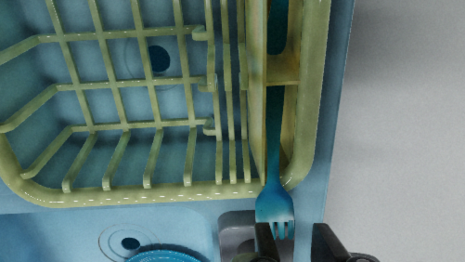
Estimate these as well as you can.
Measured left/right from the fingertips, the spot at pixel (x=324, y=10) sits 0.5 in to the right.
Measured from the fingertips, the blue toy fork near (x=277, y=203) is 1.4 in away.
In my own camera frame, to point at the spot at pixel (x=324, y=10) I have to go up.
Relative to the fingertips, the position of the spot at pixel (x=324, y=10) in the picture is higher.
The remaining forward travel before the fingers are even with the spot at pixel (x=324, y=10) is 0.3 in.
